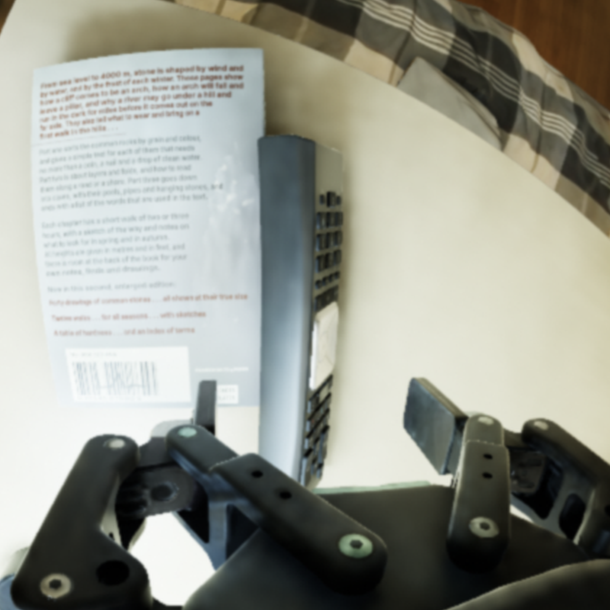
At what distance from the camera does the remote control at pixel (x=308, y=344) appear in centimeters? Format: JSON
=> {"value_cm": 18.8}
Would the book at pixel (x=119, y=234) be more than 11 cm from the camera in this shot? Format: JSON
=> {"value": true}
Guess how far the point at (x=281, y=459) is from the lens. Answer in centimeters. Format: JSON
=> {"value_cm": 20.1}
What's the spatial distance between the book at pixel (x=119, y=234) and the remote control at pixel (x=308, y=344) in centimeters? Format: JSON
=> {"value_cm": 9.7}
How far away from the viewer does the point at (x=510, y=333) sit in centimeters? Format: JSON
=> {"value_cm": 26.1}
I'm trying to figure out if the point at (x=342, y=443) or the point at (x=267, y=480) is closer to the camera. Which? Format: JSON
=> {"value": "point at (x=267, y=480)"}
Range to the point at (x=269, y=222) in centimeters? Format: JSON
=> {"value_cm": 17.9}
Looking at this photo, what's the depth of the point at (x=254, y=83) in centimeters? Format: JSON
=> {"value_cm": 17.4}
